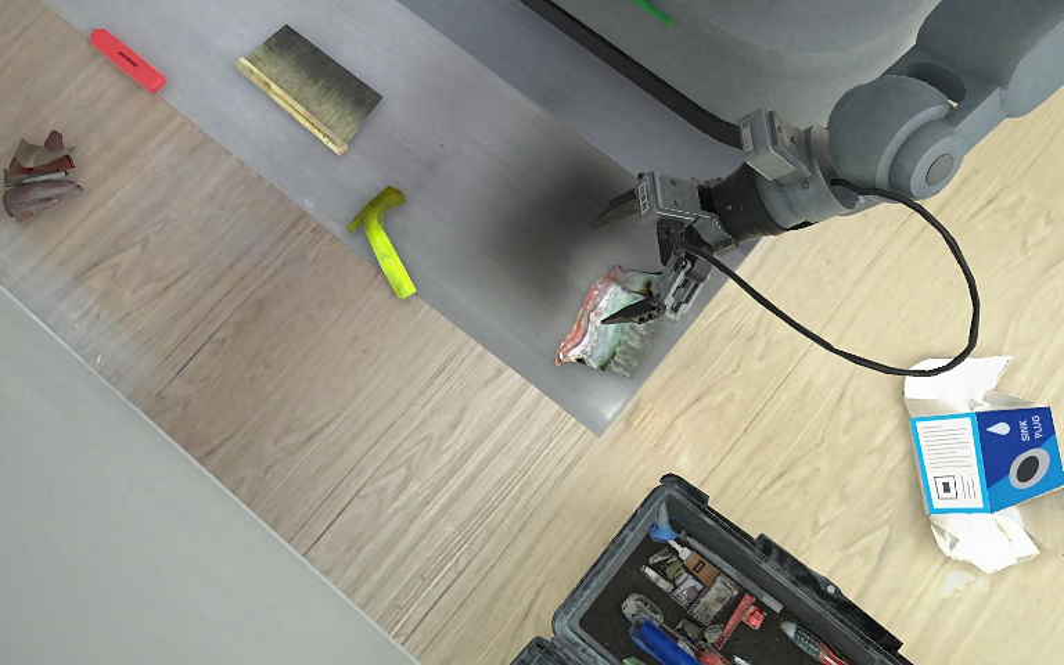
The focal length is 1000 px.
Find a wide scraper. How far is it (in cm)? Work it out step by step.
Location: (317, 82)
Edges: (286, 110), (329, 56)
Apparent span = √((329 - 286)² + (110 - 56)²) = 69 px
True span ≈ 9.5 cm
Depth = focal length × true span / apparent span = 1000 × 9.5 / 69 = 137.7 cm
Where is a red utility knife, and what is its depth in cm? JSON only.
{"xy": [117, 57], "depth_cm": 135.3}
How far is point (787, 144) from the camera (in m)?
0.760
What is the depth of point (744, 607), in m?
1.087
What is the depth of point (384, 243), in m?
1.256
